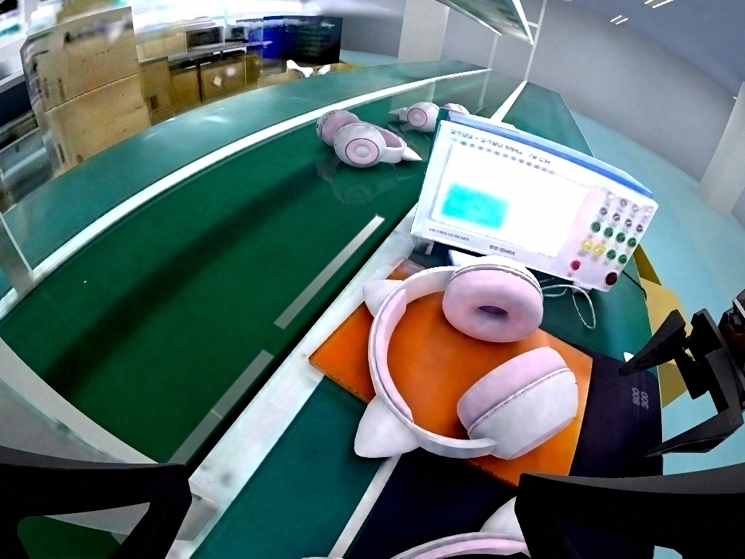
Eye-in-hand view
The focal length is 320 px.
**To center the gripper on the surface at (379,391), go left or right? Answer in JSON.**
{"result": "right"}

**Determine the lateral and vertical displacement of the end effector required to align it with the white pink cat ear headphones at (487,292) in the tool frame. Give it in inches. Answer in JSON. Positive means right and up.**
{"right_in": 4.2, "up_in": 2.5}

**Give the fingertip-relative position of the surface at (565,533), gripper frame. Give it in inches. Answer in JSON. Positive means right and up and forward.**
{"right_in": 6.9, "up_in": -6.0, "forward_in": 4.8}

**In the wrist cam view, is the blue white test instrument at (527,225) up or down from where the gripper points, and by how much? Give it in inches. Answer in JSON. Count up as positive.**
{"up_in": 5.7}

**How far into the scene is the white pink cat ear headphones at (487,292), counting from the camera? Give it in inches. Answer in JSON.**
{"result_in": 10.6}

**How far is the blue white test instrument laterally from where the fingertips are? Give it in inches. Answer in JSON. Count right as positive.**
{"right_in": 7.3}

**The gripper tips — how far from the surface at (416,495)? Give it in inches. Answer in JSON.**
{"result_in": 7.2}

